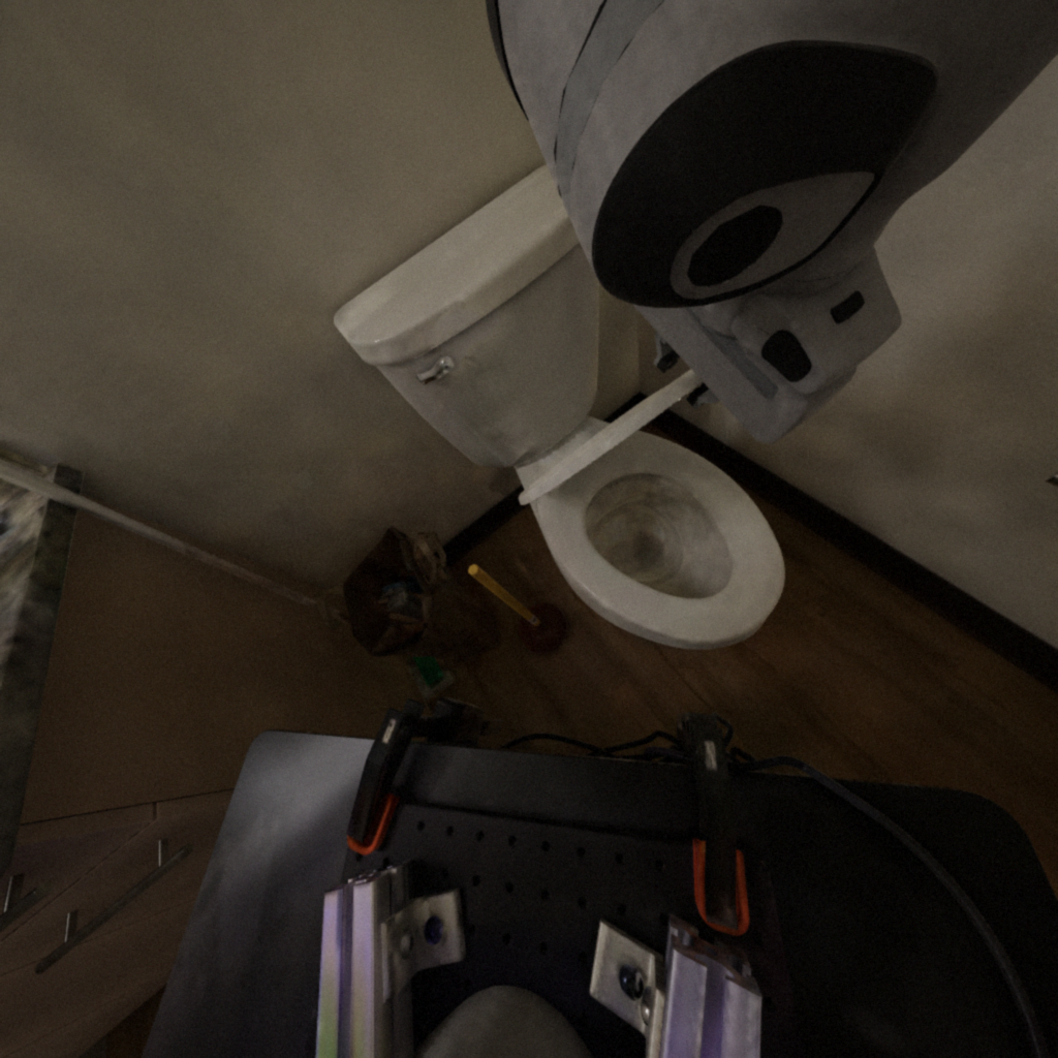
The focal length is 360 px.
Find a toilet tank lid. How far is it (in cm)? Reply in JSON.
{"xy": [413, 297], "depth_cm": 54.5}
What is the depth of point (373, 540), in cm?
102.3
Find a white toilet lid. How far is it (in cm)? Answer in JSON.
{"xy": [655, 402], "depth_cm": 33.8}
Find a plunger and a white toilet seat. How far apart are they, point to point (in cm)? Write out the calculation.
Plunger: pixel (551, 623), depth: about 104.8 cm
White toilet seat: pixel (691, 472), depth: about 70.2 cm
Gap in the image plane: about 46.2 cm
Depth gap = 104.8 - 70.2 = 34.6 cm
Distance = sqrt(gap in the image plane^2 + depth gap^2) = sqrt(46.2^2 + 34.6^2) = 57.7 cm
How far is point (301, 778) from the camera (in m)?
0.340
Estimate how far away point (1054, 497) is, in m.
0.544
